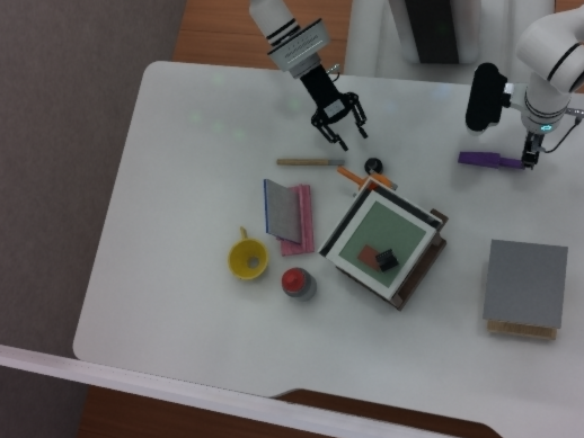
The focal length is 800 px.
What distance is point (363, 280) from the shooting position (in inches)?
48.40

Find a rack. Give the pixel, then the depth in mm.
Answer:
(304, 248), 1397 mm

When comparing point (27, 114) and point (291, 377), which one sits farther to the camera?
point (27, 114)

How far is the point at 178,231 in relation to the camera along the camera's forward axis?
4.897ft

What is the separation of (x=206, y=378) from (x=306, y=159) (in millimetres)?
427

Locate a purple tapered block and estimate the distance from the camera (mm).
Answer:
(488, 159), 1351 mm

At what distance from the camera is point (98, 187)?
2180mm

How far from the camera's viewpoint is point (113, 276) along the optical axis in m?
1.50

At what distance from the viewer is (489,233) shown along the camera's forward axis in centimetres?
133.9

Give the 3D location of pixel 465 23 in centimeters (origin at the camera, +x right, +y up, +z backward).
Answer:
(36.3, 41.1, -167.5)

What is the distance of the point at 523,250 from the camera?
3.863ft

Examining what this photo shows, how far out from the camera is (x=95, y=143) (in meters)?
2.14

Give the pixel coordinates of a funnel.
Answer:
(236, 266)

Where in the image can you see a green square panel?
(405, 233)

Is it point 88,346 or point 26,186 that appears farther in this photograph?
point 26,186

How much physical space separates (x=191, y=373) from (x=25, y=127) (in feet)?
2.57

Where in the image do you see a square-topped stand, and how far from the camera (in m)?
[532,309], 1.152 m

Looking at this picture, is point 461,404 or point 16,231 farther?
point 16,231

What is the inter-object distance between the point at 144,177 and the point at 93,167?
0.65 metres

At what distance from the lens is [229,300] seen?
4.690 feet

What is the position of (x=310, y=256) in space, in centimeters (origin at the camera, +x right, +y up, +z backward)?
(3.3, -6.5, -141.2)

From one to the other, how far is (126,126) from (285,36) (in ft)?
3.54

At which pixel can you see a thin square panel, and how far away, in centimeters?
(277, 208), 136.3 centimeters
